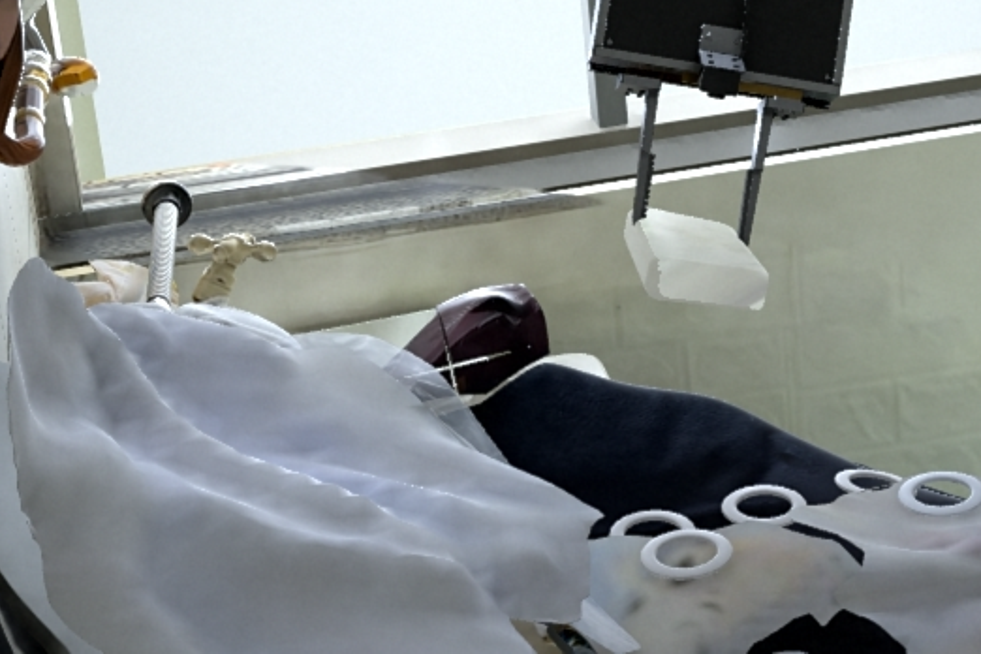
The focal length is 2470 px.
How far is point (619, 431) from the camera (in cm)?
175.1
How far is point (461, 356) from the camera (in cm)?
172.6
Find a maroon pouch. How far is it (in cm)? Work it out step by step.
Location: (512, 312)
Edge pixels: (453, 298), (505, 380)
Apparent size = √((505 − 453)² + (380 − 298)²) = 97 px
Physical size ≈ 6.8 cm
Distance = focal length × physical size / apparent size = 2470 × 6.8 / 97 = 173.2 cm
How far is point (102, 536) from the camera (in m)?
1.345
